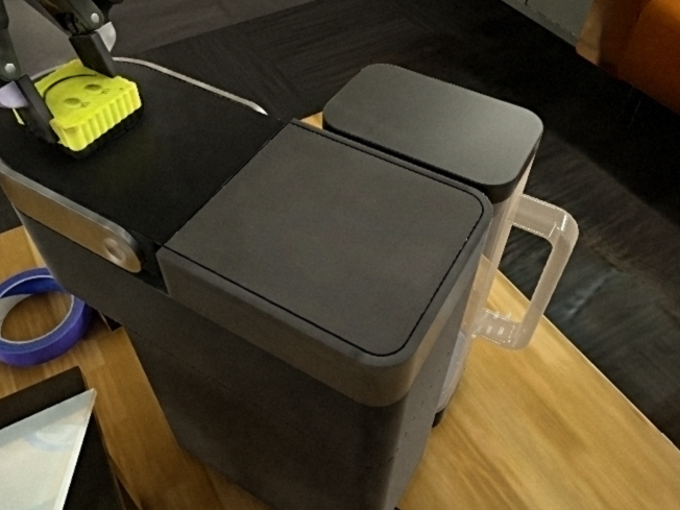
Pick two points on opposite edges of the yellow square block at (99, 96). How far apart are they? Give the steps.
True span ≈ 5.1 cm
Edge pixels: (51, 126), (127, 79)
Span in pixels = √((127 − 51)² + (126 − 79)²) = 89 px
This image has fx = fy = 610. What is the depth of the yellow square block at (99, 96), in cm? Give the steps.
Distance = focal length × true span / span in pixels = 610 × 5.1 / 89 = 35.0 cm
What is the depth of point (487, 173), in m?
0.33
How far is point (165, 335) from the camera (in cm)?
36.1
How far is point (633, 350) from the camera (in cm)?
143.8
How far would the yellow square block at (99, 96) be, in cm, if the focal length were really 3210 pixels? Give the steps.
Distance = focal length × true span / span in pixels = 3210 × 5.1 / 89 = 183.9 cm
